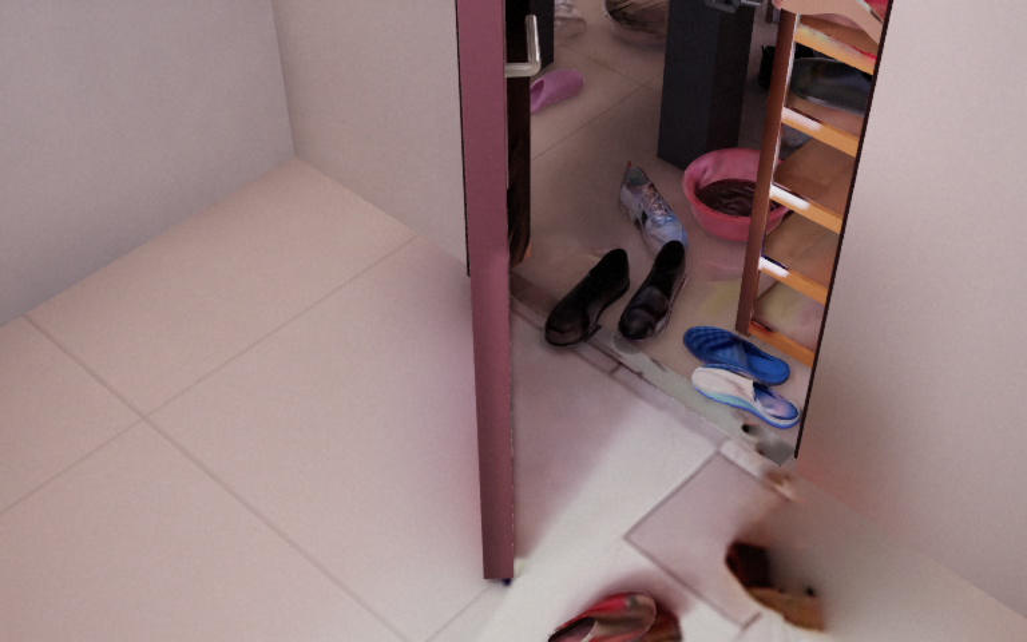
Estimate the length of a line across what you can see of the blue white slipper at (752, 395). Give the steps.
Physical span ≈ 23.0 cm
Edge pixels: (695, 370), (799, 416)
Span in pixels = sqrt((799 - 695)^2 + (416 - 370)^2) = 114 px
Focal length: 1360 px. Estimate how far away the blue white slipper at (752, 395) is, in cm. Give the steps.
Distance from the camera = focal length * physical span / span in pixels = 1360 * 23.0 / 114 = 274.4 cm
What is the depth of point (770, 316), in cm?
291.7
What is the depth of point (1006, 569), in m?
2.380
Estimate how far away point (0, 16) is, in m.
2.600
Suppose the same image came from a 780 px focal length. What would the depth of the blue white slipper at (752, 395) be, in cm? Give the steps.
Distance from the camera = focal length * physical span / span in pixels = 780 * 23.0 / 114 = 157.4 cm
